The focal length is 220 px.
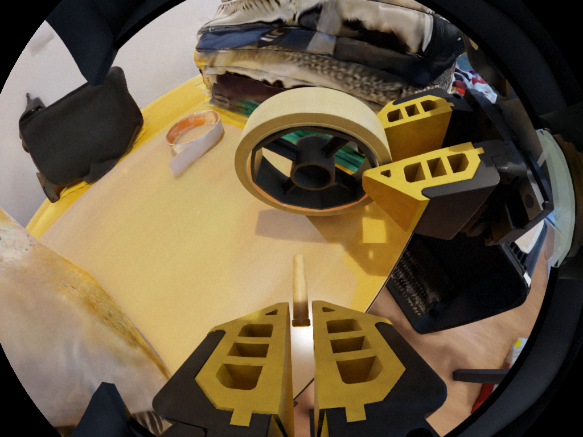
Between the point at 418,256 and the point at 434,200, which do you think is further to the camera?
the point at 418,256

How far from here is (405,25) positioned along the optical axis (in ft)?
0.28

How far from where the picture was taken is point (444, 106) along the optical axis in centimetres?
9.1

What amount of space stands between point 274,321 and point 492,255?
0.90 metres

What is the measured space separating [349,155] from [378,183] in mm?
125

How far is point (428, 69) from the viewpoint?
11.1cm

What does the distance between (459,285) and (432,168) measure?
1021 millimetres

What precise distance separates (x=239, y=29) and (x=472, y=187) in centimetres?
26.7

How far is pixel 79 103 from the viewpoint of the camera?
19.0 cm

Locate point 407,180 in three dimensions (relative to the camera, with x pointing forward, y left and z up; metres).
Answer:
(0.104, -0.062, 0.020)

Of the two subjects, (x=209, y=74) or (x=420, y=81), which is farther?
(x=209, y=74)

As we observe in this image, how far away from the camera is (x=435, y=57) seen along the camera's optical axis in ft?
0.35

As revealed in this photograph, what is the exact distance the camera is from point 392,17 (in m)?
0.09

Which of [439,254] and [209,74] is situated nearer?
[209,74]

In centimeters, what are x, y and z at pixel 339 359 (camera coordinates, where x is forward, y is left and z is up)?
(4.5, -1.2, -3.5)

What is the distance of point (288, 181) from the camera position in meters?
0.15

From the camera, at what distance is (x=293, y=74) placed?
18.3 centimetres
